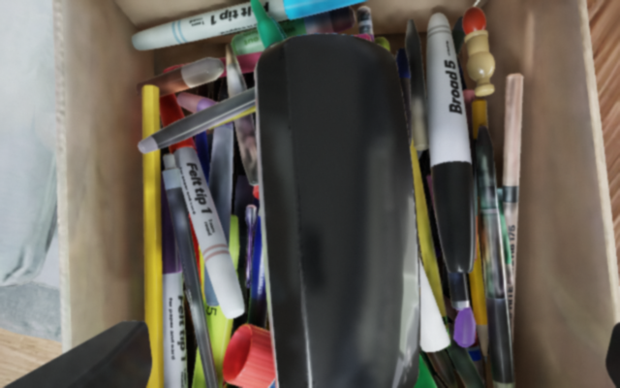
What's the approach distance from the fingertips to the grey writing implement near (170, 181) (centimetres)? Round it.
12 cm.
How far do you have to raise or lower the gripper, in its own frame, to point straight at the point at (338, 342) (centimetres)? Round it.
5 cm down.
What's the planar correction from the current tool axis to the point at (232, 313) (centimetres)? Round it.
4 cm left and 4 cm down.
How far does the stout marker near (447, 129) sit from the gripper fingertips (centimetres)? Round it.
15 cm.
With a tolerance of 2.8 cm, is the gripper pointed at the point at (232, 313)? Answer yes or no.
No.
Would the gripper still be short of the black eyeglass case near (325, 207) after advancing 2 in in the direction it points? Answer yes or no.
Yes.
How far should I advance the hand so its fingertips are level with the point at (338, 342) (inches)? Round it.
3 in.
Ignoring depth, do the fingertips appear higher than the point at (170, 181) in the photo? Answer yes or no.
No.
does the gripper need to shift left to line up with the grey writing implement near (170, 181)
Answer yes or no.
Yes.
